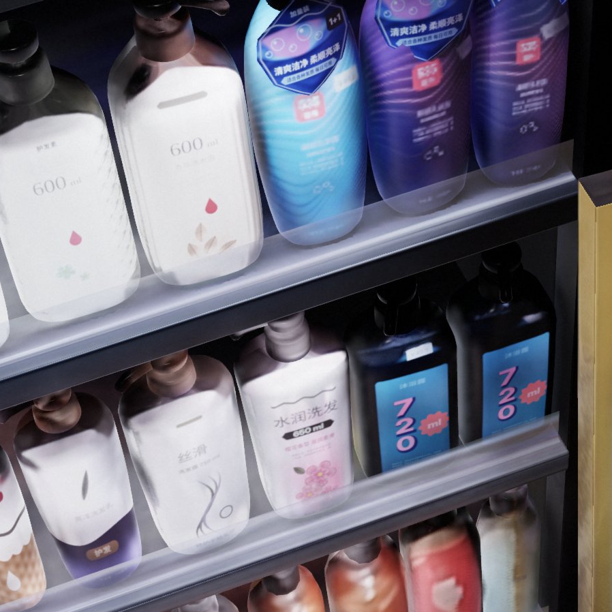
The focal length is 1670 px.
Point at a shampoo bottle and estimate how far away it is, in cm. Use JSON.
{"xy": [283, 397], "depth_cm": 121.9}
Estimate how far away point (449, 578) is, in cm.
149.2
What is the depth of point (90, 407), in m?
1.194
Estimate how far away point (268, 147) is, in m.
1.051
